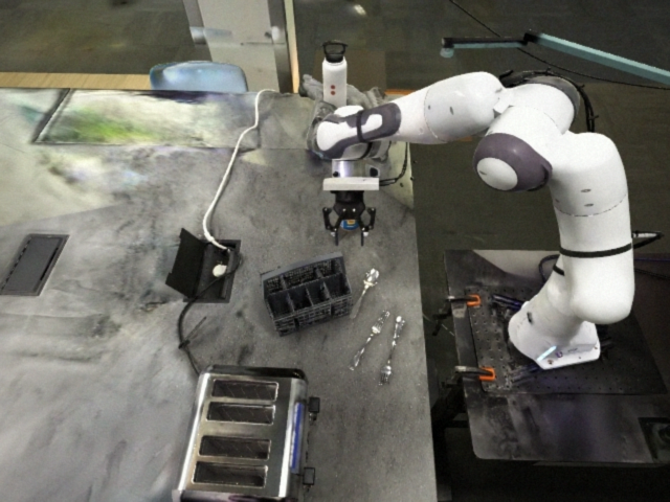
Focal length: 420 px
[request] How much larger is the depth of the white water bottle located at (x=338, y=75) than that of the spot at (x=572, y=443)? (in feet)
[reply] Approximately 1.9 feet.
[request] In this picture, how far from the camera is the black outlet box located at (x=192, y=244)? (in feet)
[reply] 4.3 feet, roughly.
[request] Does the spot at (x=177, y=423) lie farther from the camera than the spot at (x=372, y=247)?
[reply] no
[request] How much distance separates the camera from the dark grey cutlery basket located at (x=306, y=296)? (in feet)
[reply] That's 3.9 feet.
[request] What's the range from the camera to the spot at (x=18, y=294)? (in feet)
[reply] The depth is 4.1 feet.
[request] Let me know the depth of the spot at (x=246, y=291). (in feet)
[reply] Around 4.1 feet.
